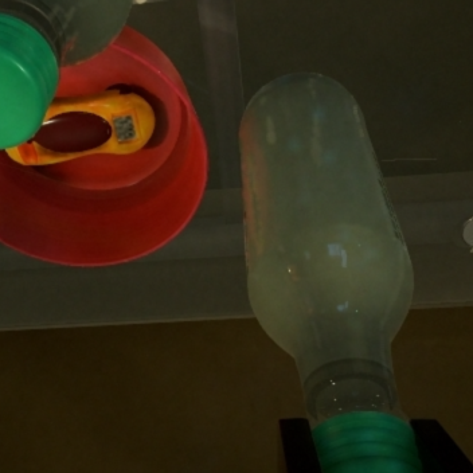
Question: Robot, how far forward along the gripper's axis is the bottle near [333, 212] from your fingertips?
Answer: 0.033m.

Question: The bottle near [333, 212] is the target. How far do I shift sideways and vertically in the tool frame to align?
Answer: Left: 0.002m, then up: 0.055m.

